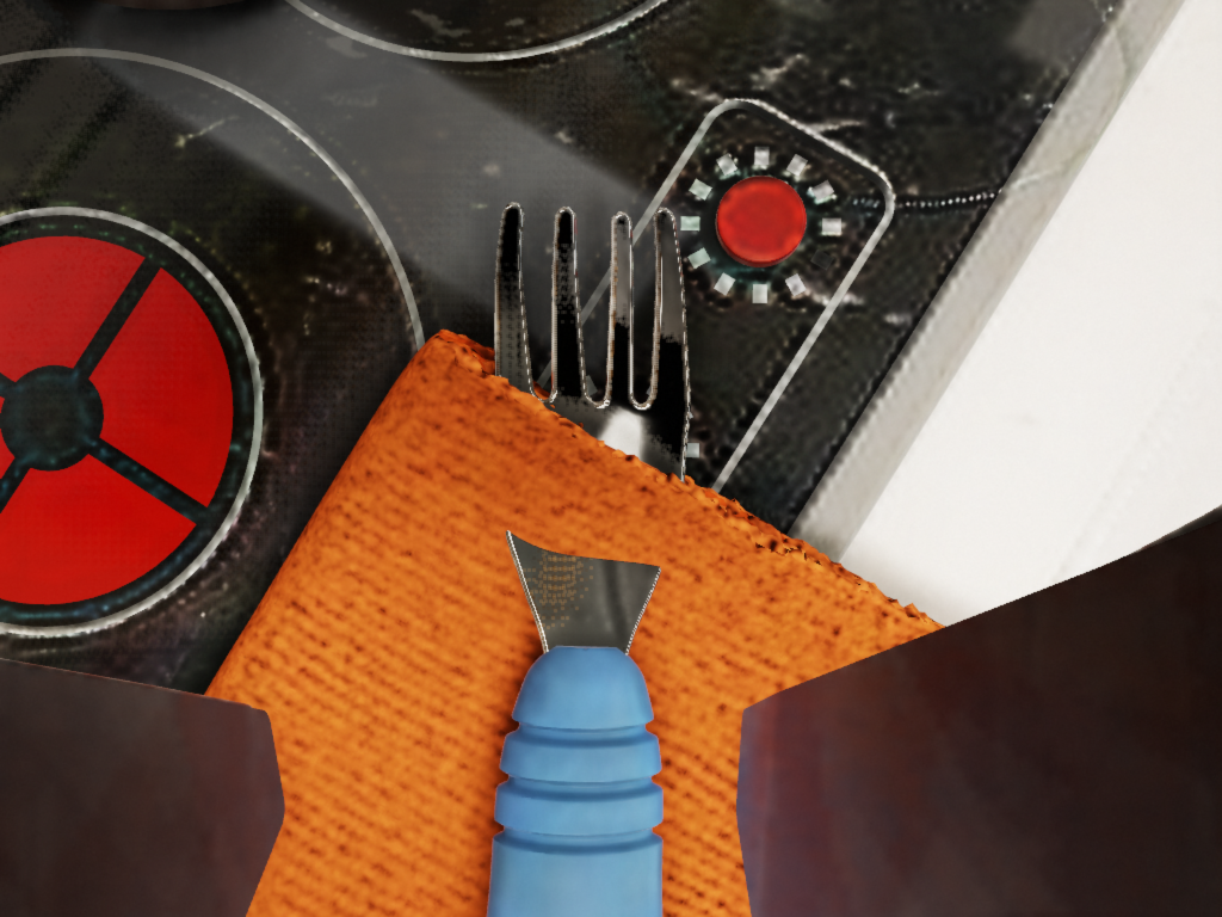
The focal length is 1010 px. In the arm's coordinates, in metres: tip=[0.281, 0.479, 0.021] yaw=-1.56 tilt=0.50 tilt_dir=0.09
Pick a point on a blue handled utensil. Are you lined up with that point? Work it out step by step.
Blue handled utensil: pixel (602, 863)
Spot straight below the gripper: (548, 694)
Gap right in the image ≈ 0.006 m
Gap up in the image ≈ -0.018 m
Image right, in the arm's axes = (cos(yaw), sin(yaw)) = (cos(-1.56), sin(-1.56)) = (0.011, -1.000)
Image up, in the arm's axes = (-sin(yaw), cos(yaw)) = (1.000, 0.011)
Move = gap right × image right + gap up × image up = 0.006 × (0.011, -1.000) + (-0.018) × (1.000, 0.011) = (-0.018, -0.006) m
New position = tip + move = (0.281, 0.479) + (-0.018, -0.006) = (0.263, 0.473) m
Distance to move = √((-0.018)² + (-0.006)²) = 0.019 m
Lined up (within 0.02 m)? 0.019 < 0.02, so yes
